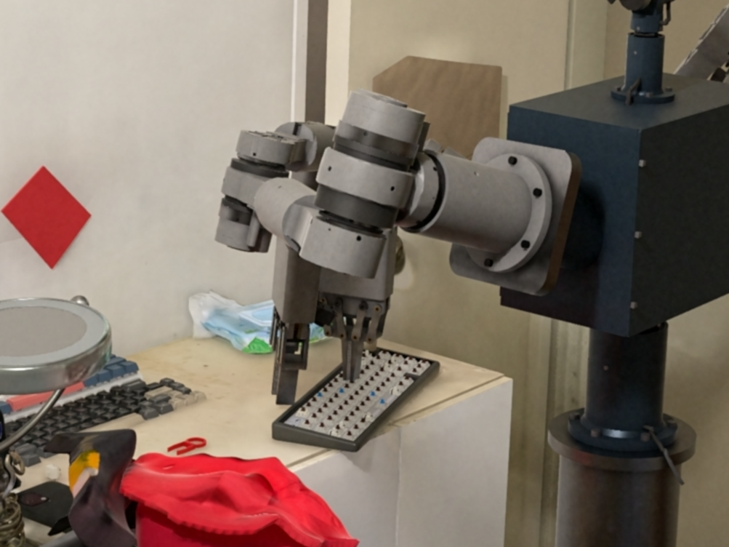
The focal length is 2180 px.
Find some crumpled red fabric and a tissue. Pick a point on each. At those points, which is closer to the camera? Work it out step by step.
Crumpled red fabric: at (222, 518), depth ≈ 209.2 cm
Tissue: at (206, 310), depth ≈ 306.5 cm
Depths: 209.2 < 306.5
Closer to the camera: crumpled red fabric
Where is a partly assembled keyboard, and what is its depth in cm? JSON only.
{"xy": [384, 386], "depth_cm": 284.4}
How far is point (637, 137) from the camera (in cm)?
215.2
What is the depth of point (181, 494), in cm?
211.2
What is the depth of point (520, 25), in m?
3.540
